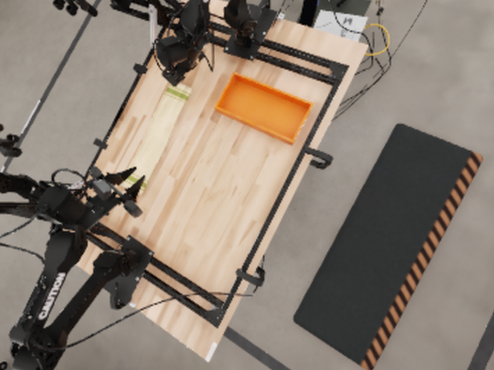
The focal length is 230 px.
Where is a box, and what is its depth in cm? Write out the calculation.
Location: (242, 107)
Endpoints: (224, 89), (303, 124)
Size in the image = √((303 − 224)² + (124 − 89)²) = 86 px
Actual size ≈ 31.4 cm
Distance = focal length × actual size ÷ size in the image = 230 × 31.4 ÷ 86 = 84.0 cm
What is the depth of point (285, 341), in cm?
147.1
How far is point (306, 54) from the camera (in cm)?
81.9
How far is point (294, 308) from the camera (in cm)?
148.7
